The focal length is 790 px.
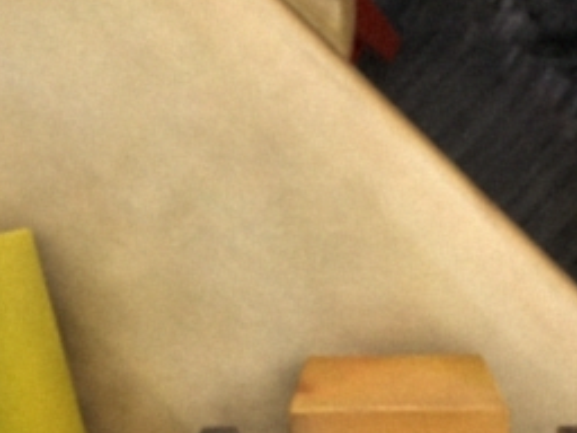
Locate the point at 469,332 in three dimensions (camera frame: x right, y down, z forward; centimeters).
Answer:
(3.9, 2.5, 16.6)

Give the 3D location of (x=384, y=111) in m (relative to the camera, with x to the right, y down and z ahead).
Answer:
(0.021, -0.023, 0.173)

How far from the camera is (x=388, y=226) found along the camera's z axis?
167mm

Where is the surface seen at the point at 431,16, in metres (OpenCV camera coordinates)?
(0.205, -0.284, 1.104)

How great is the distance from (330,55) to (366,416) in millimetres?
80

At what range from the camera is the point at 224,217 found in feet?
0.560

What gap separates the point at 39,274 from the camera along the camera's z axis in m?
0.173

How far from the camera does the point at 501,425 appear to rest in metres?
0.131

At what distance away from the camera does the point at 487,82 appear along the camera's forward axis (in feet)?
3.611

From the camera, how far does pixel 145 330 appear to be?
17.5cm

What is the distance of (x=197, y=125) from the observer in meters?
0.170

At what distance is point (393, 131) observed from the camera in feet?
0.560

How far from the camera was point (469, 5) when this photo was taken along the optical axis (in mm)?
1096
